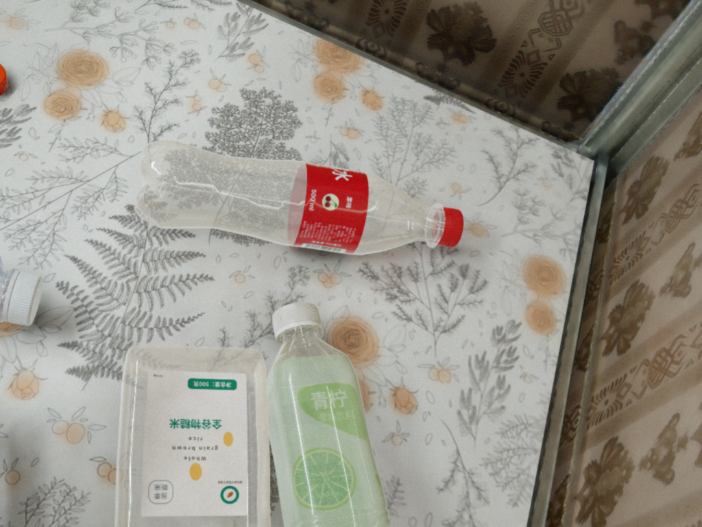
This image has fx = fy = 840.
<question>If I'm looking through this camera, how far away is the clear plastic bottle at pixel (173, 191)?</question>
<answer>Estimated at 560 millimeters.</answer>
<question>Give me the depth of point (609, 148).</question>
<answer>Roughly 788 millimeters from the viewpoint.</answer>
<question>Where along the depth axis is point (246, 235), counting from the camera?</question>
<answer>It's 623 millimeters away.</answer>
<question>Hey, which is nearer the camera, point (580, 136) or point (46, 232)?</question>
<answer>Point (46, 232), it seems.</answer>
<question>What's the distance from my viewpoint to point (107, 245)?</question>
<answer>588 millimeters.</answer>
